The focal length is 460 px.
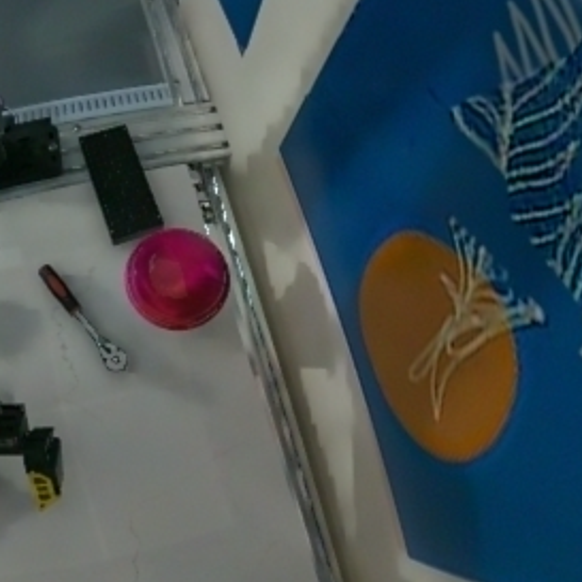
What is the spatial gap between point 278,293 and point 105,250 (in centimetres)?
20.8

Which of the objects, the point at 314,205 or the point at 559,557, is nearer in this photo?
the point at 559,557

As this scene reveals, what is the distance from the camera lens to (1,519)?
0.375m

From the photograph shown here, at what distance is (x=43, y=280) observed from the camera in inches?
17.53

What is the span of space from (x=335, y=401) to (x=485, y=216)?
28.1 centimetres

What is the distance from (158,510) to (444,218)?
0.397m

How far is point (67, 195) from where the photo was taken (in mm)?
491

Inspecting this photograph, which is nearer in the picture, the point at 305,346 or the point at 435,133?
the point at 435,133

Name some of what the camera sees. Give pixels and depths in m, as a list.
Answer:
- black bar (120, 156): 0.505 m

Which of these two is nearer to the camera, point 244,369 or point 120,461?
point 120,461

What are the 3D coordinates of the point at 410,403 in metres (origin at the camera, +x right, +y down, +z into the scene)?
(0.092, 0.086, 0.337)

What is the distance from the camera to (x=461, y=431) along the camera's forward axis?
28.5cm

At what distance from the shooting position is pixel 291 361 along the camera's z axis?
55.5 centimetres

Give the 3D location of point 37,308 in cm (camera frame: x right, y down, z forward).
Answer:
(-27.6, 2.2, 44.8)

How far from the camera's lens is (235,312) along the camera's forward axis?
526 millimetres

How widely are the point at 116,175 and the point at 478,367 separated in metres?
0.435

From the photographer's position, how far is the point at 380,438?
0.389 m

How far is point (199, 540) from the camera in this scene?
1.440ft
